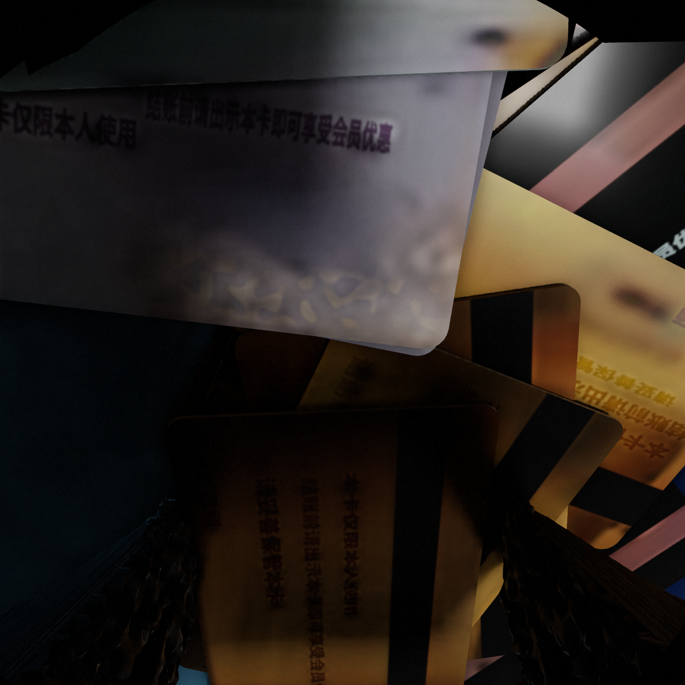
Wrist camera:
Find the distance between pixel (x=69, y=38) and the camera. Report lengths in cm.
1.5 cm

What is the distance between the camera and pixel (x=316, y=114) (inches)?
2.8 in

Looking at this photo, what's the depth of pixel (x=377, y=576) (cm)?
10.7 cm

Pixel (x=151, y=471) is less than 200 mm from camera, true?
yes

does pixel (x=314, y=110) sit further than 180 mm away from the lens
no

